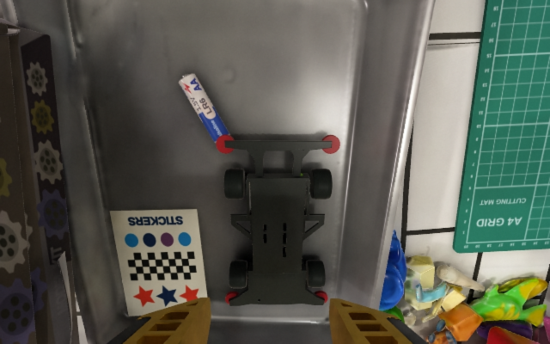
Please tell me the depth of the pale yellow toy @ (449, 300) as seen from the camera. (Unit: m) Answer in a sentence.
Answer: The camera sees the pale yellow toy @ (449, 300) at a depth of 0.245 m.
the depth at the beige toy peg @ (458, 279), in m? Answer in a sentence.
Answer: The beige toy peg @ (458, 279) is at a depth of 0.237 m.
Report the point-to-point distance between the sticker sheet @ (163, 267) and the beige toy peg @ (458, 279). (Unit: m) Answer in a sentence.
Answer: The direct distance between the sticker sheet @ (163, 267) and the beige toy peg @ (458, 279) works out to 0.253 m.
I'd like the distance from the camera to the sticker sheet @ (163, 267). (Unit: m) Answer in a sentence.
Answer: The camera sees the sticker sheet @ (163, 267) at a depth of 0.237 m.
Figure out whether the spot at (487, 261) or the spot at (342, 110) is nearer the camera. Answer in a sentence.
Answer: Of the spot at (342, 110) and the spot at (487, 261), the shallower in depth is the spot at (342, 110).
